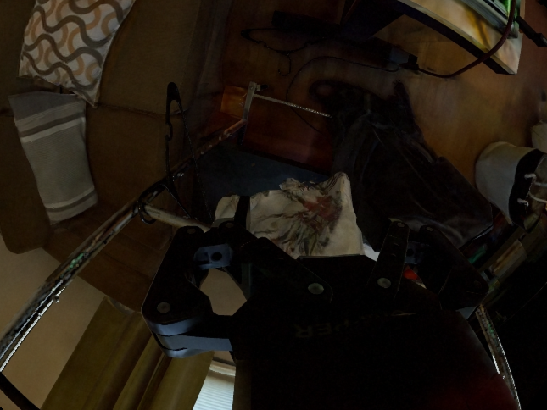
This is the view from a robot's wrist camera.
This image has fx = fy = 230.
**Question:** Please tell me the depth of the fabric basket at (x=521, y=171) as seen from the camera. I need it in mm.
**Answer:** 659mm

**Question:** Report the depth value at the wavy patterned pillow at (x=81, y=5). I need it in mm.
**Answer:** 328mm

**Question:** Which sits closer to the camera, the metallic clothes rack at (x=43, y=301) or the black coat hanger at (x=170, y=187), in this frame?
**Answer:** the metallic clothes rack

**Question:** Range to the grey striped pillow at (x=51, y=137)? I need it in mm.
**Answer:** 571mm

